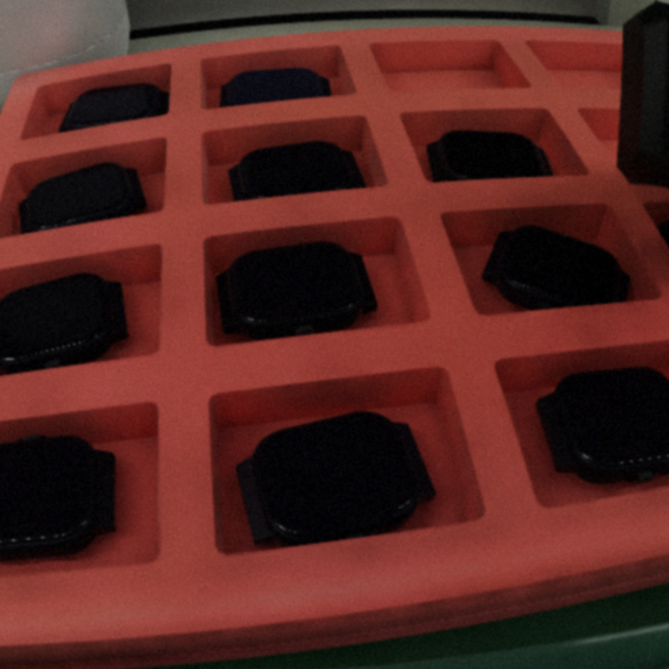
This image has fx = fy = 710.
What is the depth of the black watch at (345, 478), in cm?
23.5
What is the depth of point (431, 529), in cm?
20.8
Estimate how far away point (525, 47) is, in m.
0.371
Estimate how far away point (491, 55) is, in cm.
38.5
